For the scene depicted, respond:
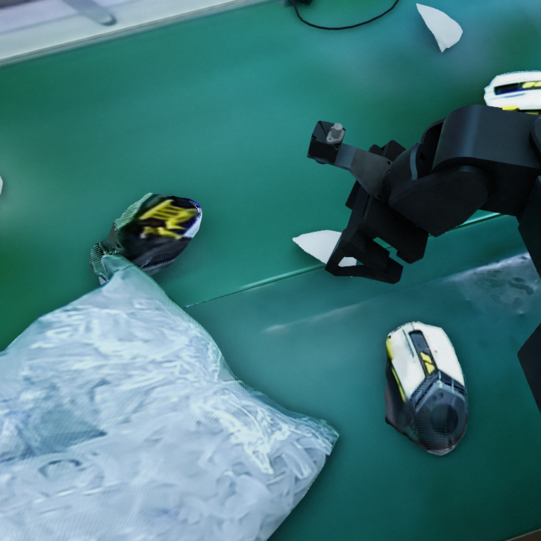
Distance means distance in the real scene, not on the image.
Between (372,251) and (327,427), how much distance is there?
0.17 m

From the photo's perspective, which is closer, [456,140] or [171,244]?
[456,140]

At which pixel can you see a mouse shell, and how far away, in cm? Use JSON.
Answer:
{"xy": [148, 239], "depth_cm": 68.0}

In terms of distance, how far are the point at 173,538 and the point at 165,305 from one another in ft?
0.70

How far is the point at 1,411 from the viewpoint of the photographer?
603 mm

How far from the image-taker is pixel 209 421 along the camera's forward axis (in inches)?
22.92

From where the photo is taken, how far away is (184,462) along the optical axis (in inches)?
22.43

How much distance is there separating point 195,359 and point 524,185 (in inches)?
12.62

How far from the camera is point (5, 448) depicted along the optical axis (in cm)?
59.7

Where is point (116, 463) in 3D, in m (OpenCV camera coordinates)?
(-0.136, 0.171, 0.581)

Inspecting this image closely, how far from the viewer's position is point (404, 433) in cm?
61.5

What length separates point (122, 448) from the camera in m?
0.59

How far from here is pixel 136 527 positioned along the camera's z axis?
1.784ft

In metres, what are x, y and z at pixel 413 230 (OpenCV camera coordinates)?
(0.126, -0.035, 0.581)

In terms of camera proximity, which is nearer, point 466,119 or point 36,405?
point 466,119

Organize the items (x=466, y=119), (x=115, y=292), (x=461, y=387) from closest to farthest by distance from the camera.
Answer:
(x=466, y=119)
(x=461, y=387)
(x=115, y=292)

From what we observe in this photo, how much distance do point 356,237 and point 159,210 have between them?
23.3 cm

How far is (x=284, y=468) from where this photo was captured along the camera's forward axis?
579 mm
